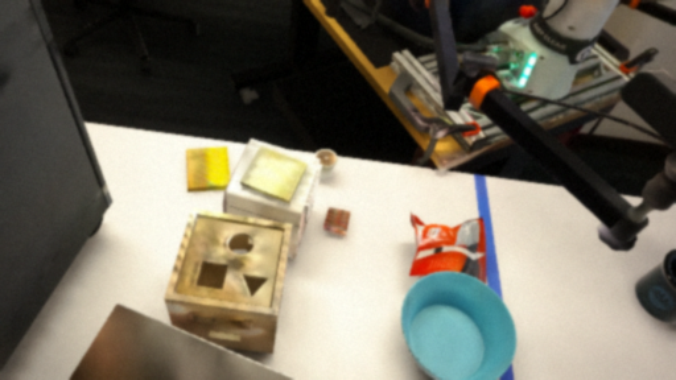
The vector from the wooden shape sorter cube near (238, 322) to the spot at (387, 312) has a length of 0.256 m.
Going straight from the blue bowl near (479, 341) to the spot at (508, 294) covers 0.108 m.
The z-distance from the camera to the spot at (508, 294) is 0.874 m.
